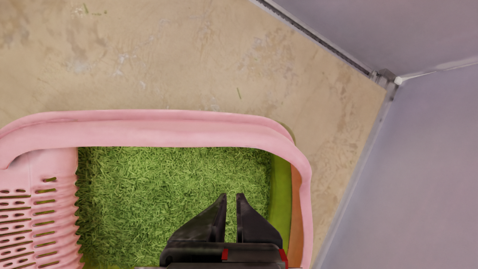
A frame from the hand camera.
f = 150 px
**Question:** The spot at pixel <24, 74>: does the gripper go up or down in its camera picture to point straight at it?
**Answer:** up

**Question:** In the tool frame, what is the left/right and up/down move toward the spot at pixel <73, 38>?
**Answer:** left: 241 millimetres, up: 222 millimetres

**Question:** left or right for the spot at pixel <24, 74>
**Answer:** left

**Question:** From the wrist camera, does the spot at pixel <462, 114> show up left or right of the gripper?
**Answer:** right

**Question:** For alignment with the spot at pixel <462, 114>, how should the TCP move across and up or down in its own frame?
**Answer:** right: 392 millimetres, up: 115 millimetres

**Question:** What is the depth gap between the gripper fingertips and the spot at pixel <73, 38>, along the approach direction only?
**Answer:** approximately 62 millimetres

